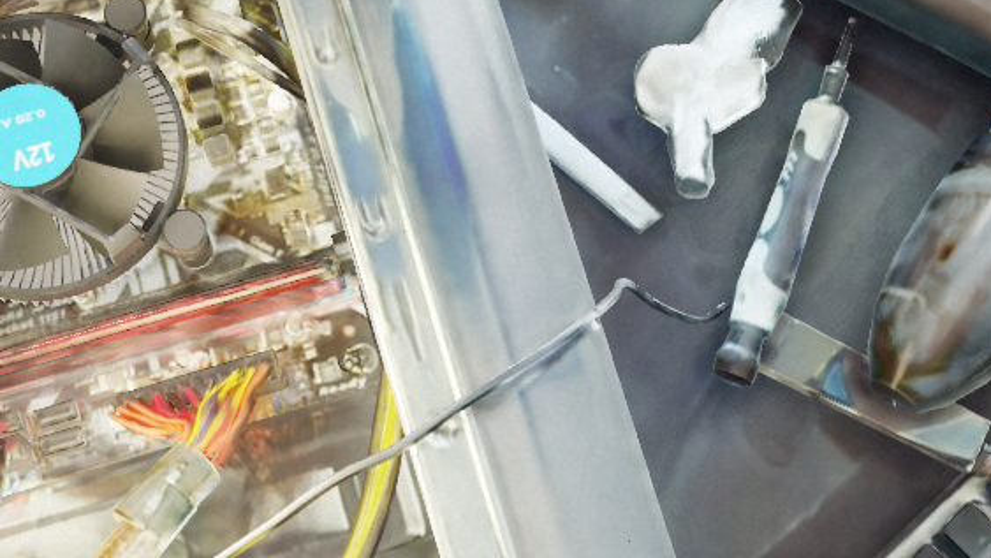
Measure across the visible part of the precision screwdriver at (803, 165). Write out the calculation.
Real size ≈ 13.6 cm
Endpoints: (731, 383), (853, 17)
Apparent size = √((853 − 731)² + (383 − 17)²) = 386 px
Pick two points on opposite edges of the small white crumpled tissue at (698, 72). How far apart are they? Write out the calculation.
Real size ≈ 4.0 cm
Endpoints: (656, 47), (756, 107)
Apparent size = √((756 − 656)² + (107 − 47)²) = 117 px
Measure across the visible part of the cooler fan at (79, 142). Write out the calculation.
Real size ≈ 9.1 cm
Endpoints: (53, 12), (109, 286)
Apparent size = √((109 − 53)² + (286 − 12)²) = 280 px
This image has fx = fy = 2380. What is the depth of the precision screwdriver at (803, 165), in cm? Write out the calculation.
Distance = focal length × real size ÷ apparent size = 2380 × 13.6 ÷ 386 = 83.9 cm
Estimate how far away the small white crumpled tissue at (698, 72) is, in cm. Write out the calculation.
Distance = focal length × real size ÷ apparent size = 2380 × 4.0 ÷ 117 = 81.4 cm
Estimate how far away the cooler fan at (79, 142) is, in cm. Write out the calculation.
Distance = focal length × real size ÷ apparent size = 2380 × 9.1 ÷ 280 = 77.3 cm
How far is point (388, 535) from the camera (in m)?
0.765
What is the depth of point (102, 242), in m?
0.729
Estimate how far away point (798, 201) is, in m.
0.795
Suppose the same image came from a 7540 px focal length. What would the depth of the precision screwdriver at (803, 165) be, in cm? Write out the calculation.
Distance = focal length × real size ÷ apparent size = 7540 × 13.6 ÷ 386 = 265.7 cm
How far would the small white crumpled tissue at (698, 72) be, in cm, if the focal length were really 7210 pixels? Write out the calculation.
Distance = focal length × real size ÷ apparent size = 7210 × 4.0 ÷ 117 = 246.5 cm
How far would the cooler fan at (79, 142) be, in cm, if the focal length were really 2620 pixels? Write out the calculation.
Distance = focal length × real size ÷ apparent size = 2620 × 9.1 ÷ 280 = 85.2 cm
